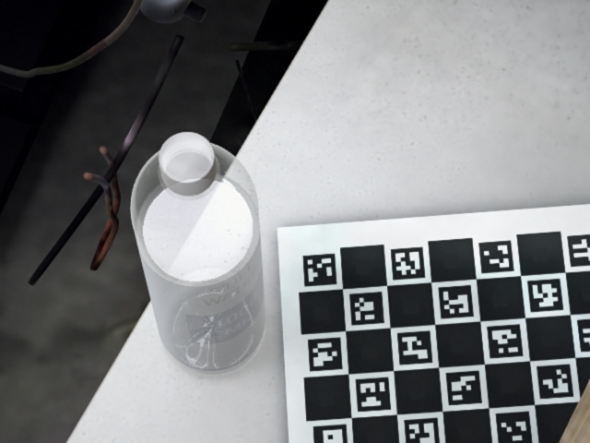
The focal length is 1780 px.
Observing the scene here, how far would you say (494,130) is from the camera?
49.66 inches

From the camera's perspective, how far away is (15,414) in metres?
2.078

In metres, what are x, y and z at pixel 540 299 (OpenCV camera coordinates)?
(0.165, 0.052, 1.196)

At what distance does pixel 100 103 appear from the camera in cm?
222.6

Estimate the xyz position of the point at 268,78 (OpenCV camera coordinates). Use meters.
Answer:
(-0.032, -0.175, 2.187)

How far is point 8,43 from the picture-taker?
2045mm

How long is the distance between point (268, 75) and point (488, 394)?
1068 mm

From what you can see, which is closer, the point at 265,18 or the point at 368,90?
the point at 368,90

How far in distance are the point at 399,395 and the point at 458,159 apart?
7.15 inches

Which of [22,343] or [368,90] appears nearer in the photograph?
[368,90]

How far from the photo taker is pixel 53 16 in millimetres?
2057

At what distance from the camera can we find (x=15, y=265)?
214.7 centimetres

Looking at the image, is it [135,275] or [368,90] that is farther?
[135,275]

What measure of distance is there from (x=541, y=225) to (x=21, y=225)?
1.075m

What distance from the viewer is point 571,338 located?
1185mm

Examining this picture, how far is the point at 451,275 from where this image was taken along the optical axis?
120.7 cm

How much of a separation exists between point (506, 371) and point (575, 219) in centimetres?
11.9
